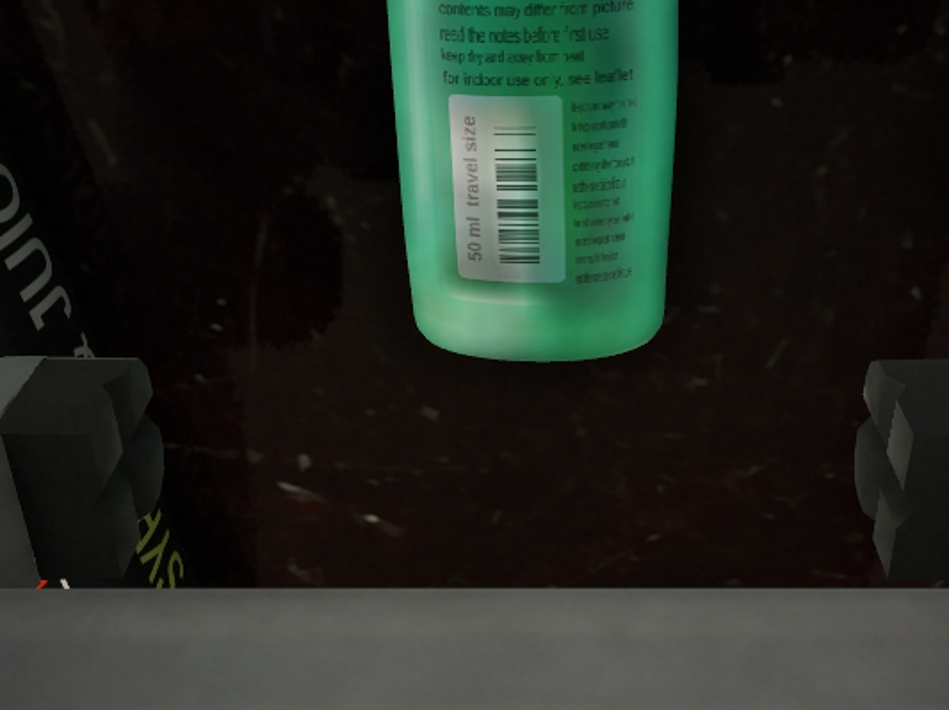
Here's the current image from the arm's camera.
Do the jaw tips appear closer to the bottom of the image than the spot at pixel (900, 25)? Yes.
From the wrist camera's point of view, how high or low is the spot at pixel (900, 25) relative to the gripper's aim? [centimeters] To bring the jaws onto the spot at pixel (900, 25) vertically in the wrist view, the gripper should travel 2.4cm up.
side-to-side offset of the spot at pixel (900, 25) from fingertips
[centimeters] Seen from the wrist camera, the spot at pixel (900, 25) is offset from the fingertips by 5.7cm right.
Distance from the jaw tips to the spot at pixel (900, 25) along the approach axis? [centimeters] Along the tool axis, the spot at pixel (900, 25) sits beyond the tool tip by 6.8cm.
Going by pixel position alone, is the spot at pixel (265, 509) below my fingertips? Yes.
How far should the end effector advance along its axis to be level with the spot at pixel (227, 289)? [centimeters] In the gripper's forward direction, the gap from the tips to the spot at pixel (227, 289) measures 6.9cm.
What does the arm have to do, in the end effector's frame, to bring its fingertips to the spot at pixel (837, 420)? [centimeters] The TCP reaches the spot at pixel (837, 420) after a tool-frame translation of 5.6cm right, 4.7cm down and 6.8cm forward.
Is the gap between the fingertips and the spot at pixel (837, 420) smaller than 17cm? Yes
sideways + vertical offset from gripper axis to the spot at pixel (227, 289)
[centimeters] The alignment correction needed for the spot at pixel (227, 289) in the gripper frame is 5.0cm left and 2.1cm down.
